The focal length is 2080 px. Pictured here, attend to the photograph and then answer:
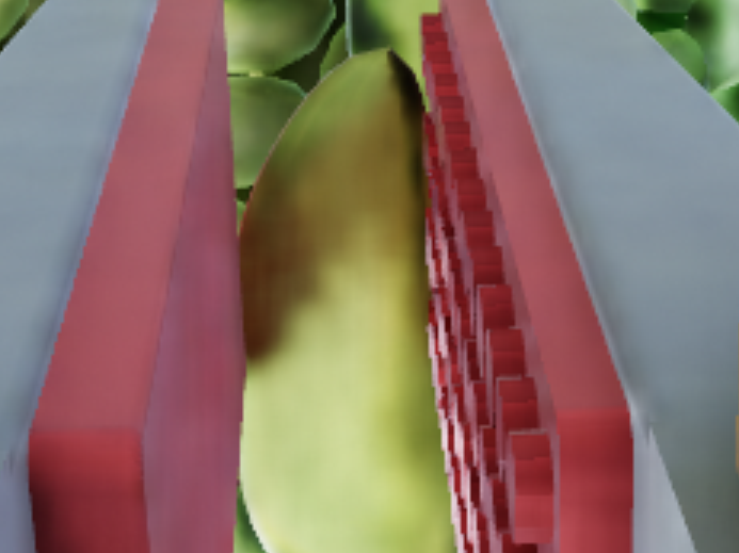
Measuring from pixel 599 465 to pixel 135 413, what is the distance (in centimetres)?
1.2

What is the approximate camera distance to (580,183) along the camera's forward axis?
2.76 inches

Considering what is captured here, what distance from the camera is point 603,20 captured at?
9.1 cm

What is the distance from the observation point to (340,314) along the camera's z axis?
109mm

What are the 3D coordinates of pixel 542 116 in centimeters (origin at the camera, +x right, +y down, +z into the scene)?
(0.6, -0.6, 7.8)

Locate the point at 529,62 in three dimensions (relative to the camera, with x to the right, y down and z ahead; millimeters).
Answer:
(7, -9, 85)

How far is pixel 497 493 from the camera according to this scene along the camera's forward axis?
6.6 cm

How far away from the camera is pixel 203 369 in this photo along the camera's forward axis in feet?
0.26

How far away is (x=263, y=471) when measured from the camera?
0.11m

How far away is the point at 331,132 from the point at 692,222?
43 millimetres

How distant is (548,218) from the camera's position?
7.0 cm

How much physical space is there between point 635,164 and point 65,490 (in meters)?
0.03

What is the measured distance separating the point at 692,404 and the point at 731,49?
0.13m

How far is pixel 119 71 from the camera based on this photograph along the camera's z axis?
0.284ft

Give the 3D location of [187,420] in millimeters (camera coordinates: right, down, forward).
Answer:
(-6, 5, 70)

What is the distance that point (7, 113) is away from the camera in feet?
0.27

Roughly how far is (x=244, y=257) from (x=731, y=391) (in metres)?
0.06
